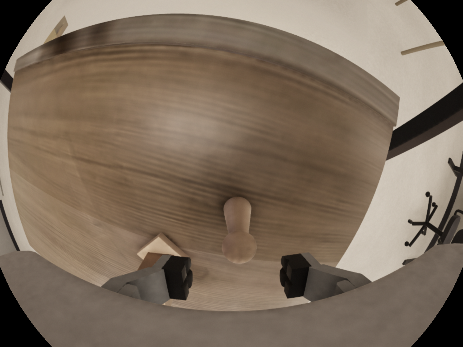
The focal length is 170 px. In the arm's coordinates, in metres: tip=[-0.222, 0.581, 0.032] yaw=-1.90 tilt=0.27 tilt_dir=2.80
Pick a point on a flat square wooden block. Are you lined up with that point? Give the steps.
Flat square wooden block: pixel (163, 244)
Going straight down, the gripper lands at: (236, 260)
Gap right in the image ≈ -0.070 m
Gap up in the image ≈ -0.034 m (measured in the arm's xy plane; from this camera angle, the point appears above the landing spot)
Image right, in the arm's axes = (cos(yaw), sin(yaw)) = (cos(-1.90), sin(-1.90)) = (-0.323, -0.946)
Image up, in the arm's axes = (-sin(yaw), cos(yaw)) = (0.946, -0.323)
Move = gap right · image right + gap up · image up = -0.070 · (-0.323, -0.946) + (-0.034) · (0.946, -0.323) = (-0.010, 0.077) m
Target = tip + move = (-0.222, 0.581) + (-0.010, 0.077) = (-0.232, 0.658) m
Distance to move = √((-0.010)² + 0.077²) = 0.078 m
Lined up (within 0.02 m)? 0.078 ≥ 0.02, so no
